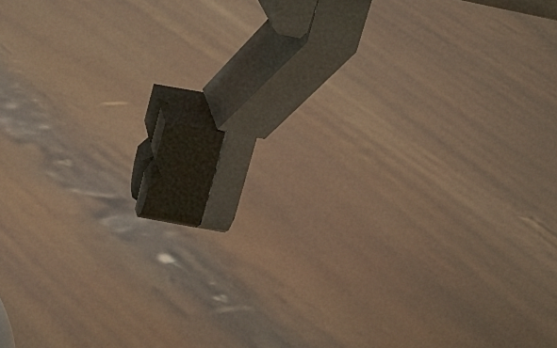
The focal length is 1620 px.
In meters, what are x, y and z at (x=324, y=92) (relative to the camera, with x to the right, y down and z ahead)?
(0.014, -0.024, 0.483)

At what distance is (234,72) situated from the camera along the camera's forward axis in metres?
0.256

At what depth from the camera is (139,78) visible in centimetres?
47.0

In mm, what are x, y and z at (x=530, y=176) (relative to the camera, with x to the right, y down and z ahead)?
(70, 1, 458)

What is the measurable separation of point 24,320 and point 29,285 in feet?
0.046

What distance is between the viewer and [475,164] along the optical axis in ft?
1.505

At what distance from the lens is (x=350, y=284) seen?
39.2 cm

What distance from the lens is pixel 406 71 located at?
19.91 inches

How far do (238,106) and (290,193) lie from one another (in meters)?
0.182

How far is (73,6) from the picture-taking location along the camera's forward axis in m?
0.506

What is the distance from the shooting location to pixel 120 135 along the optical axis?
17.24 inches

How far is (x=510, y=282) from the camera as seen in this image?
40.6 cm

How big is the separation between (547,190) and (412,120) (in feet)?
0.154

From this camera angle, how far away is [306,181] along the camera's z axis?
0.433 meters

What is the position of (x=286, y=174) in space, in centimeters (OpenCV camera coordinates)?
(0.2, 0.0, 43.5)
